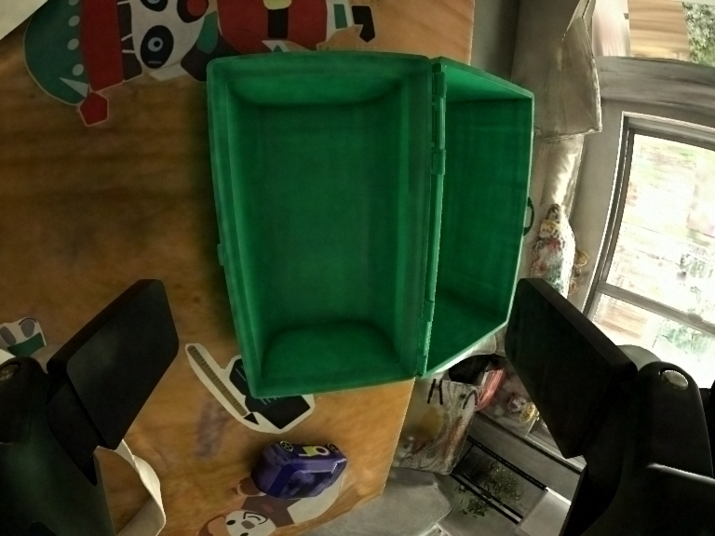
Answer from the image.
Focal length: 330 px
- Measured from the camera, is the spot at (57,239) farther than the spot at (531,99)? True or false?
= False.
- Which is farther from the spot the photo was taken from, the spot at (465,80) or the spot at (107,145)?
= spot at (465,80)
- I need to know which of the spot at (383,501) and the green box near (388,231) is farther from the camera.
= spot at (383,501)
